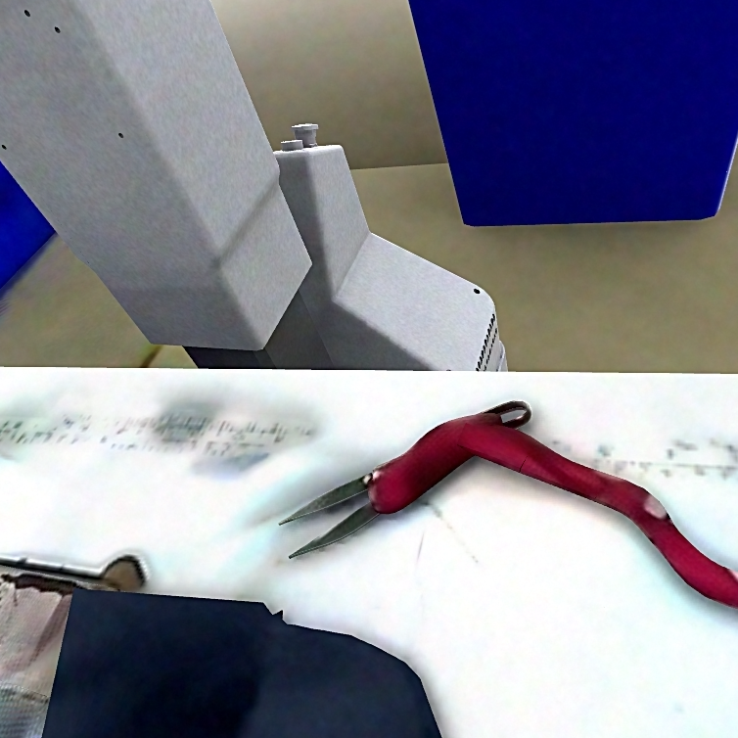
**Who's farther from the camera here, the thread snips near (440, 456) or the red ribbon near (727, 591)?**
The thread snips.

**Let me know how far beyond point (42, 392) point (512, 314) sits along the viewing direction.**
100.5 cm.

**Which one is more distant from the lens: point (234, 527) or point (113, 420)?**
Point (113, 420).

